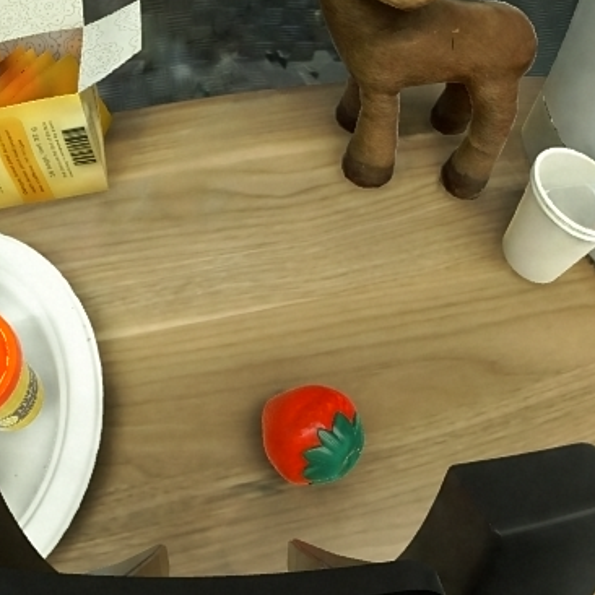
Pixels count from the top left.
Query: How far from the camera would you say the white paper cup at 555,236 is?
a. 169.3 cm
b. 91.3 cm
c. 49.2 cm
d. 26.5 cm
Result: d
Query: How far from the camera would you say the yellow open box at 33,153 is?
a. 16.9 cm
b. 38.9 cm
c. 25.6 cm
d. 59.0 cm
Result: c
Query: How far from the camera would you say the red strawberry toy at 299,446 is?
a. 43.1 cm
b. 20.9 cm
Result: b
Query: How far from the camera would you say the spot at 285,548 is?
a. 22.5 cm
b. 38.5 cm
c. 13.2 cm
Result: a
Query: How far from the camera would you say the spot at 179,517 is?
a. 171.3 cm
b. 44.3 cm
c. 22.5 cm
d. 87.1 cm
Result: c
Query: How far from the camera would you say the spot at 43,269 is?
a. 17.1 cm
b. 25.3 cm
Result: b
